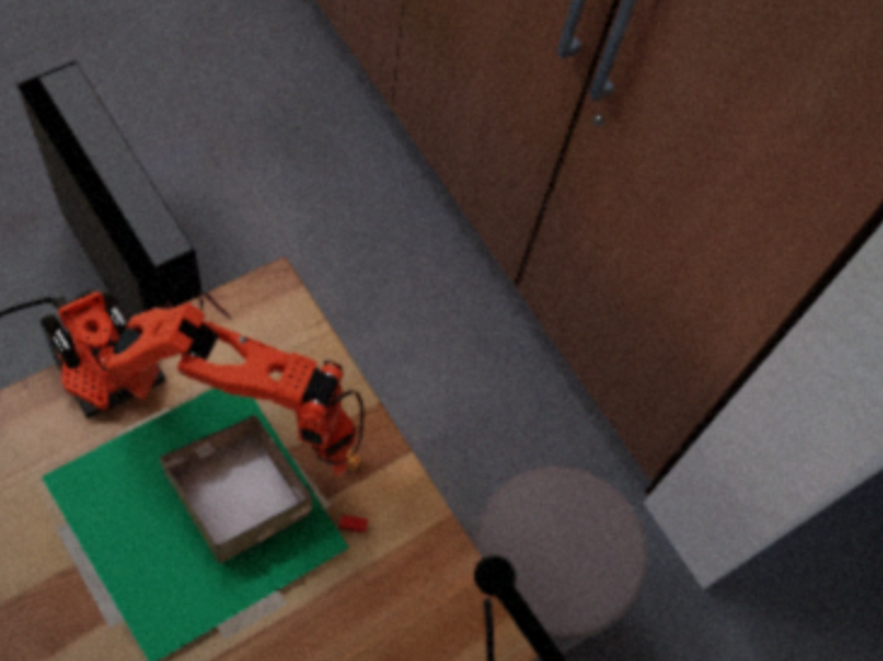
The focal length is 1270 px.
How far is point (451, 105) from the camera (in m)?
2.212
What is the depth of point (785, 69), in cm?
139.3
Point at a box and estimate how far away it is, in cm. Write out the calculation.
Location: (238, 507)
Edges: (210, 436), (268, 537)
Apparent size = √((268 − 210)² + (537 − 436)²) = 116 px
Actual size ≈ 13.2 cm
Depth = focal length × actual size / apparent size = 1270 × 13.2 / 116 = 144.5 cm
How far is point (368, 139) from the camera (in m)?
2.520
